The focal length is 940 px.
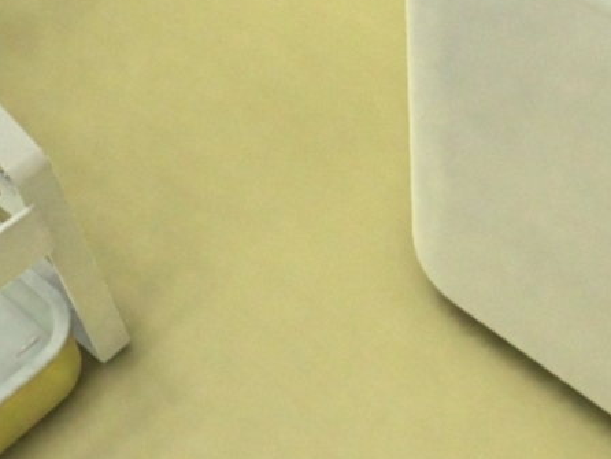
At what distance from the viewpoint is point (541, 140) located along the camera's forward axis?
0.229 m

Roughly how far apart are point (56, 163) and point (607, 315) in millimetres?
247

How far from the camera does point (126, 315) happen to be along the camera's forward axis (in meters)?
0.349

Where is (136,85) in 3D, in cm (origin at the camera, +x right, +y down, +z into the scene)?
(-7.7, -6.6, 43.4)

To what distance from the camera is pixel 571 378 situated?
284mm

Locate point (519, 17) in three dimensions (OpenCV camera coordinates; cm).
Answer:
(4.9, -4.9, 20.9)

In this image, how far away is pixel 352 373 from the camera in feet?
1.050

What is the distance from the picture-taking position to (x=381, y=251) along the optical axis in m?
0.352

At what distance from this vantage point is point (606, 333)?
0.257m

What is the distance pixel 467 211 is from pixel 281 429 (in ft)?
0.311

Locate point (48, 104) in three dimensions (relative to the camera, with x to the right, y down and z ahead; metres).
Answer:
(-0.115, -0.057, 0.432)

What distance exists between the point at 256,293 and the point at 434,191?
9.2cm

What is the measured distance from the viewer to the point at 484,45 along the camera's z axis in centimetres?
22.5

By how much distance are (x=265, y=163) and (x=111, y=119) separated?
0.255 feet

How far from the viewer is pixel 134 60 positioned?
446 millimetres

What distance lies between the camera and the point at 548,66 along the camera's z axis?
0.694 feet
